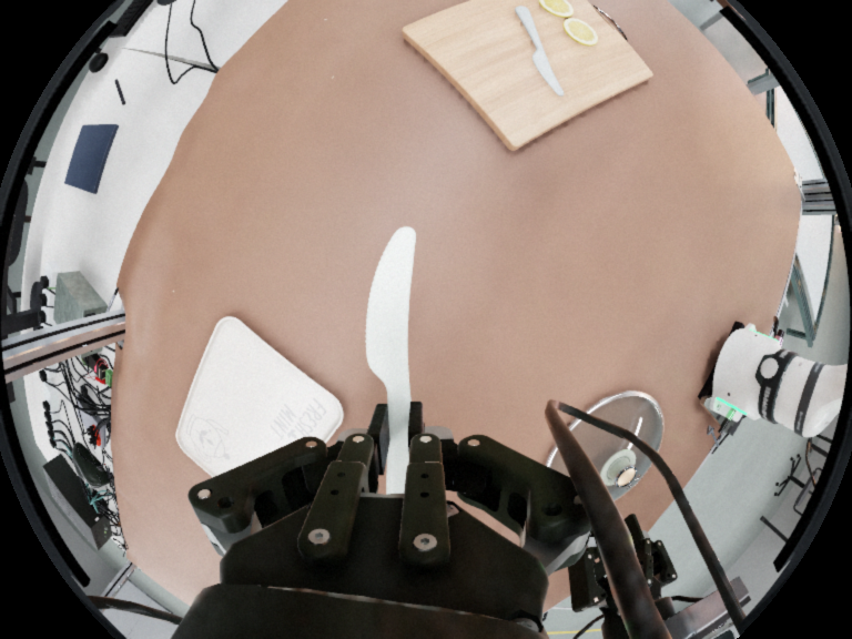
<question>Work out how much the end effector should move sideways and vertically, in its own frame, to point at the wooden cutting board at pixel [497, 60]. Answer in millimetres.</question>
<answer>right by 110 millimetres and up by 370 millimetres</answer>
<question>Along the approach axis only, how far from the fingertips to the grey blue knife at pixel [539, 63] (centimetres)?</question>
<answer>18.3 centimetres</answer>
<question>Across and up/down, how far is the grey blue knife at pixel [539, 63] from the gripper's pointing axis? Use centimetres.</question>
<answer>right by 16.8 centimetres and up by 37.3 centimetres</answer>
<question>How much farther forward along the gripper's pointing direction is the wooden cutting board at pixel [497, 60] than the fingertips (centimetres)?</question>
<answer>18.7 centimetres</answer>
